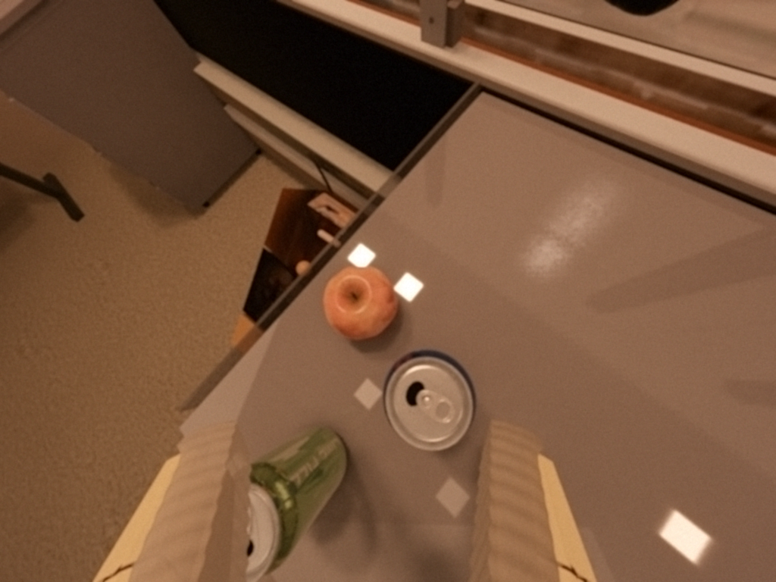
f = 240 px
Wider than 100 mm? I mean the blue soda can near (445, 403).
no
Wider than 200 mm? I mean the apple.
no
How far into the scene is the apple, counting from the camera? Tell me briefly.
The depth of the apple is 232 mm.
